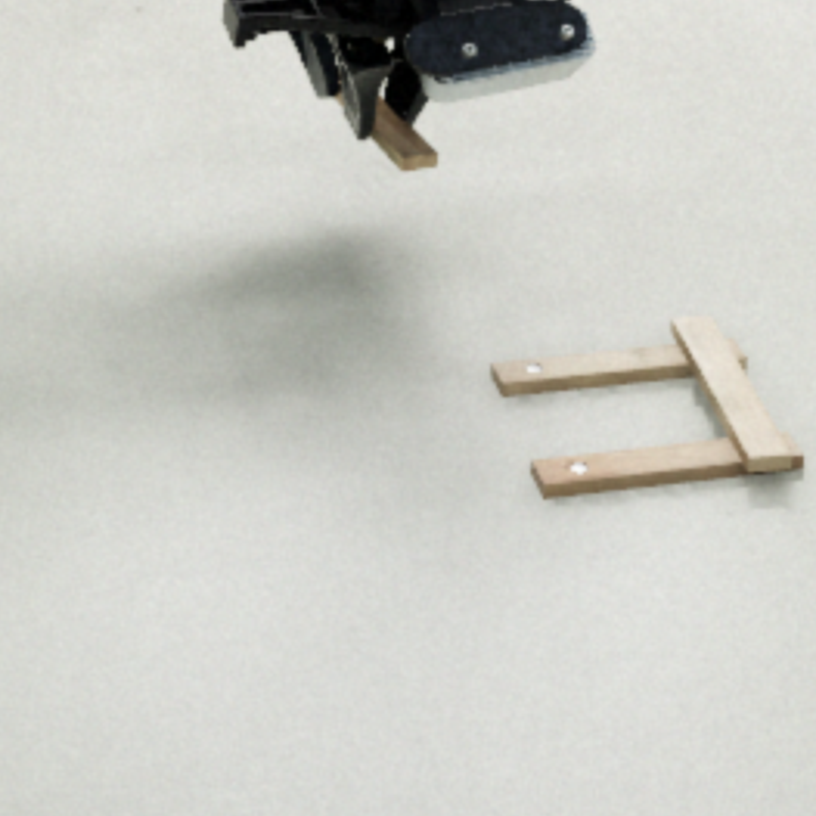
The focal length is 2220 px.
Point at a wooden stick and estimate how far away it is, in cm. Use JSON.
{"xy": [653, 463], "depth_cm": 89.8}
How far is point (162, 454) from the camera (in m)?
0.93
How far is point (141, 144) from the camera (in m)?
1.19
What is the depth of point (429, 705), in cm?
78.7
